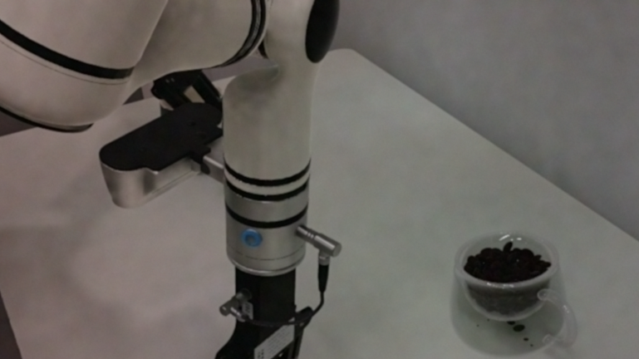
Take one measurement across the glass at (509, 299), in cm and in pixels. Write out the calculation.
Actual size ≈ 12.0 cm
Edges: (497, 231), (520, 357)
Size in pixels = √((520 − 497)² + (357 − 231)²) = 128 px
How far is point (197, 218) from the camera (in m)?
1.177
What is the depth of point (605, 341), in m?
0.918
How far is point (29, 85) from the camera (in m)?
0.396
